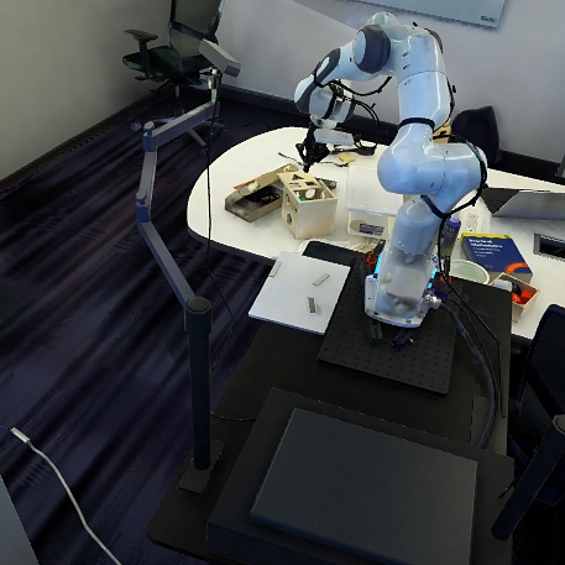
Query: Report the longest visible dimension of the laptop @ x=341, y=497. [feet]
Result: 1.1 ft
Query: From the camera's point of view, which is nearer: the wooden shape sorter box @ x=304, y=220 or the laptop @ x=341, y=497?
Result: the laptop
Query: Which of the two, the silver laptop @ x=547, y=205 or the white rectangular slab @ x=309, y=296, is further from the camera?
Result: the silver laptop
